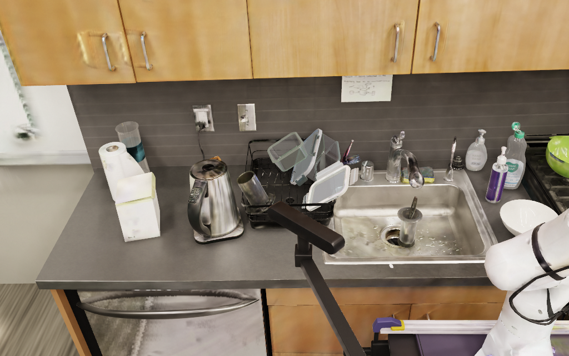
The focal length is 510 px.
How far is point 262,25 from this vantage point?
4.605 ft

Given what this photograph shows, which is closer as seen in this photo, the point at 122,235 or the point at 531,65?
the point at 531,65

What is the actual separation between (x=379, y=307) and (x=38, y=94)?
153.6 cm

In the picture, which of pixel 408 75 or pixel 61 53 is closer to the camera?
pixel 61 53

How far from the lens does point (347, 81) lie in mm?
1816

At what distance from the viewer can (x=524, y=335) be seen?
1.145 m

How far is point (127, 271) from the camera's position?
62.62 inches

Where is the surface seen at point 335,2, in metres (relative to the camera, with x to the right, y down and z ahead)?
(0.135, -0.466, 1.364)

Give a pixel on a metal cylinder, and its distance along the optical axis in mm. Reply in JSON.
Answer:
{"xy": [246, 187], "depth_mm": 1635}

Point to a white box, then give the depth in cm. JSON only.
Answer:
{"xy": [131, 209], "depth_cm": 163.2}

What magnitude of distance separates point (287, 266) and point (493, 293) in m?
0.644

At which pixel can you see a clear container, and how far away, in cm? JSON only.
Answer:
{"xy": [285, 152], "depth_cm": 194.0}

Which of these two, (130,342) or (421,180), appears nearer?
(421,180)

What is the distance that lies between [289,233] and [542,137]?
1015mm

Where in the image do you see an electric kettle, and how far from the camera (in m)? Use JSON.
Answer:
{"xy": [209, 192], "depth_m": 1.580}

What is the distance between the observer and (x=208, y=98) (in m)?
1.869

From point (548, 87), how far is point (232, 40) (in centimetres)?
114.7

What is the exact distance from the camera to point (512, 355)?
3.836 ft

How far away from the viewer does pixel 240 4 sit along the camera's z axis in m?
1.371

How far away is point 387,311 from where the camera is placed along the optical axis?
1.651 m

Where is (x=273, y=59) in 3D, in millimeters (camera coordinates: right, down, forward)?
(-31, -336, 1462)
